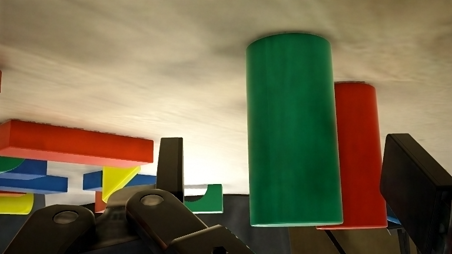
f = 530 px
Taken left-right from the claw, the red plank block seen at (x=90, y=145) is located 0.087 m to the left.
To be in line with the point at (x=352, y=175), the fingertips should slide 0.035 m to the right.
The remaining forward travel before the fingers are even with the red plank block seen at (x=90, y=145) is 0.123 m.
Along where the gripper points, the separation between its tips and the point at (x=206, y=27) is 0.007 m.
The arm's lateral step to align the jaws with the green arch block seen at (x=206, y=203) is 0.014 m to the left.
With respect to the gripper tips, the lateral displacement of the point at (x=206, y=27) is 0.024 m to the left.
